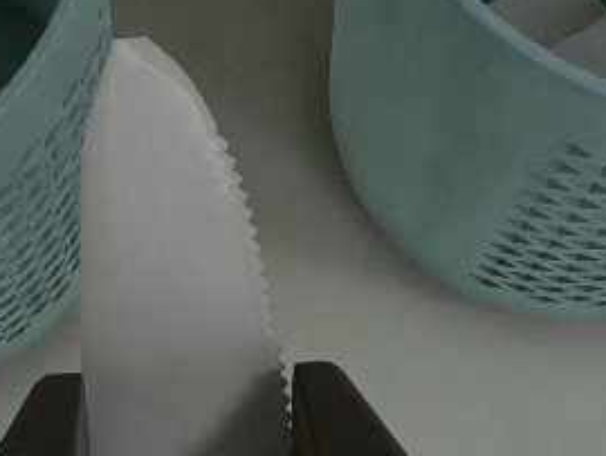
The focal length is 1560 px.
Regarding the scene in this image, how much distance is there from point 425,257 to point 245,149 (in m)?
0.040

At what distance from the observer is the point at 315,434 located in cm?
9.9

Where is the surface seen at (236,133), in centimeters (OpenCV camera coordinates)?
(-1.2, -1.8, 29.2)

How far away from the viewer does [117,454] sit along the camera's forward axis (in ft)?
0.377

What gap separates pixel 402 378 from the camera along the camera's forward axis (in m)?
0.280

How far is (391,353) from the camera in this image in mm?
281

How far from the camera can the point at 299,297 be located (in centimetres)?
28.3

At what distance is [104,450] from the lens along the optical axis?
115 millimetres

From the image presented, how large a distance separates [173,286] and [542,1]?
15.8 centimetres

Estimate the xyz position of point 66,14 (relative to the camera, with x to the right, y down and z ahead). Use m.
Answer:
(-0.028, -0.025, 0.182)

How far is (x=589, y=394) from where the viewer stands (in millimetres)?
281

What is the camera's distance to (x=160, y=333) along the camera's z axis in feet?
0.372

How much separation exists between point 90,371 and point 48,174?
101 mm

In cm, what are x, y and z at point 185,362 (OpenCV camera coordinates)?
(-0.9, 1.0, 11.4)

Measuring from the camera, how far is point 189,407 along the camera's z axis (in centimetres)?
11.5

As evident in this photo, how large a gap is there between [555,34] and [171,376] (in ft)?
0.541
